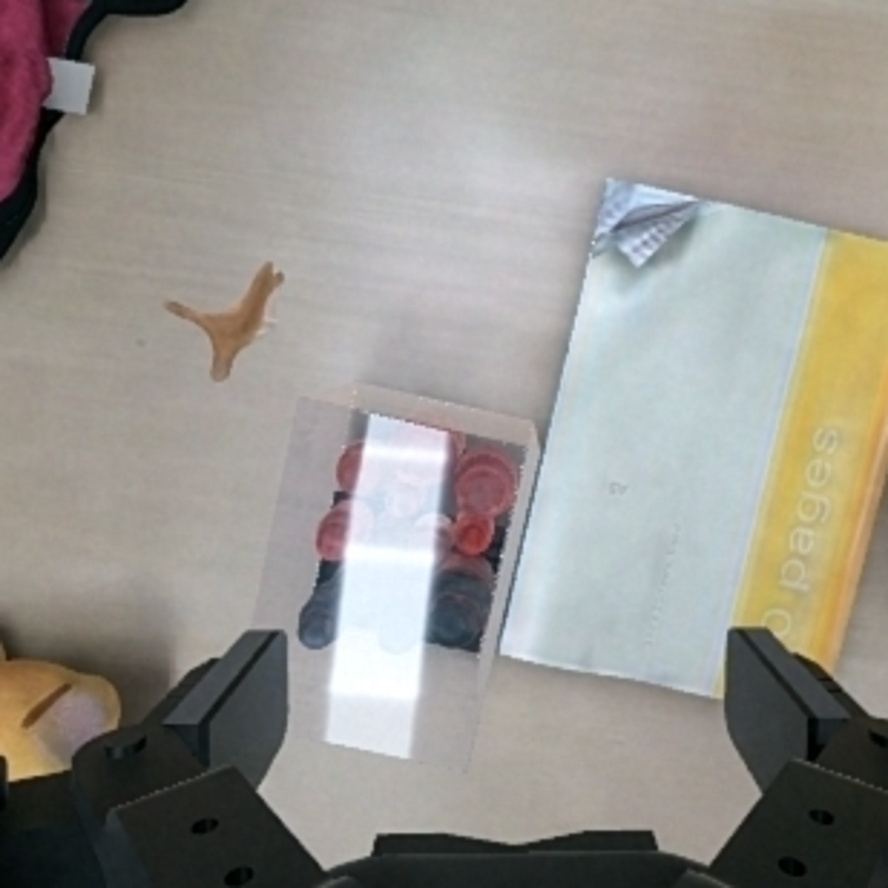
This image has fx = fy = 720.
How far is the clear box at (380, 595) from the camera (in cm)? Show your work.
Physical size ≈ 12.3 cm
Edge pixels: (347, 746), (425, 396)
Size in the image = √((425 − 347)² + (746 − 396)²) = 359 px
Depth = focal length × physical size / size in the image = 720 × 12.3 / 359 = 24.7 cm
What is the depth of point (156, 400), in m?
0.311
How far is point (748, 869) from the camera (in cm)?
6.5
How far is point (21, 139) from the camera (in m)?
0.288
